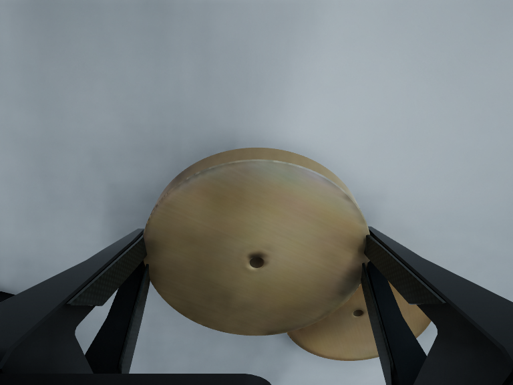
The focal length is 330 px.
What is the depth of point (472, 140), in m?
0.154
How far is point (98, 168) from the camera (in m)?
0.164
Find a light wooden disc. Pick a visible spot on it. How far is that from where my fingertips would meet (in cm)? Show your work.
Where the fingertips would meet: pixel (256, 243), depth ≈ 14.1 cm
Light wooden disc: pixel (266, 237), depth ≈ 12.6 cm
Forward = object depth − fingertip depth = 12.6 − 14.1 = -1.5 cm
Right of the fingertips ≈ 0.4 cm
Down from the fingertips ≈ -0.5 cm
Distance = √(forward² + right² + down²) = √((-1.5)² + 0.4² + (-0.5)²) = 1.6 cm
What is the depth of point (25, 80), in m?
0.143
